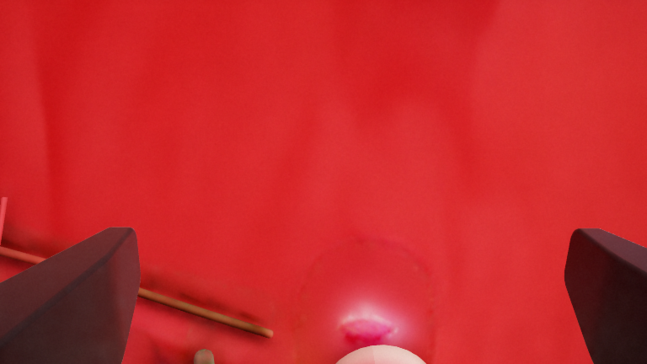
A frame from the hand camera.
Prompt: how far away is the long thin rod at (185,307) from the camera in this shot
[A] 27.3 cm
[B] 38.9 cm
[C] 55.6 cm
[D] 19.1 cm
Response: D

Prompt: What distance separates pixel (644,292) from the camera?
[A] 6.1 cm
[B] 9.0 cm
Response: B

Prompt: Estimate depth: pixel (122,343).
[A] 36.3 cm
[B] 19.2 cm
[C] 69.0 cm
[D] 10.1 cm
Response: D

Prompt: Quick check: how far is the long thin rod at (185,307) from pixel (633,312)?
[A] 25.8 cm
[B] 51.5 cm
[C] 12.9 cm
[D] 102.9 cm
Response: C

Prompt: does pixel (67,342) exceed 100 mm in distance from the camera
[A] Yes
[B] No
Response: B

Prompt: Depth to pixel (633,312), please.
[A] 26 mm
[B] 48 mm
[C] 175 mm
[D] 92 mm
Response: D

